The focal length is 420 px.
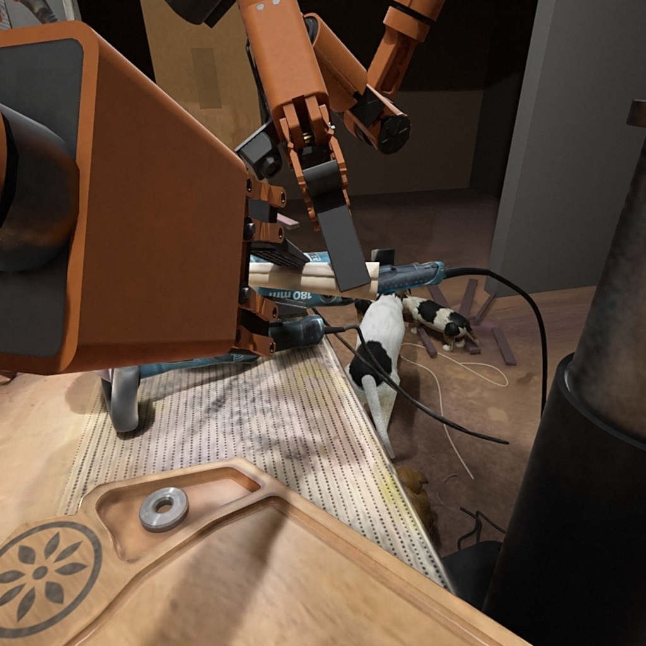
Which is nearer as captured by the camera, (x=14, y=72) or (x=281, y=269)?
(x=14, y=72)

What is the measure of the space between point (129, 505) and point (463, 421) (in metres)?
1.588

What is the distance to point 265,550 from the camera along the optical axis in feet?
1.071

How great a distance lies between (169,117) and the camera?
12.4 cm

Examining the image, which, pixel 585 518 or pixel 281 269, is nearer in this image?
pixel 281 269

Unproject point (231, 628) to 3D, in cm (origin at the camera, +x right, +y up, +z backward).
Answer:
(-6.0, -20.1, -28.0)

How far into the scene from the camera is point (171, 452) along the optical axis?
44.5 cm

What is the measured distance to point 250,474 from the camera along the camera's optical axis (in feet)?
1.285

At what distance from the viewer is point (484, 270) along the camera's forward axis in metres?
0.771

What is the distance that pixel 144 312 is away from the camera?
120 mm

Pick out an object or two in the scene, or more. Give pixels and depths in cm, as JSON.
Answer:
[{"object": "grey metal ring", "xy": [180, 501], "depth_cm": 37.0}, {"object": "black cable", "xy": [409, 399], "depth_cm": 79.7}]

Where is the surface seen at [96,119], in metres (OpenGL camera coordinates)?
(-0.053, 0.047, -0.099)

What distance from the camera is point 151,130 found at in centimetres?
11.7

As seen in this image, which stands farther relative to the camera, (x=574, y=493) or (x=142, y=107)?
(x=574, y=493)

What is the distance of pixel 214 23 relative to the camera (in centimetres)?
42.9

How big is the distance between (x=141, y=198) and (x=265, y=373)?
464mm

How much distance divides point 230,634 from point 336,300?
0.487m

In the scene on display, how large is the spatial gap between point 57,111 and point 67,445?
0.451 m
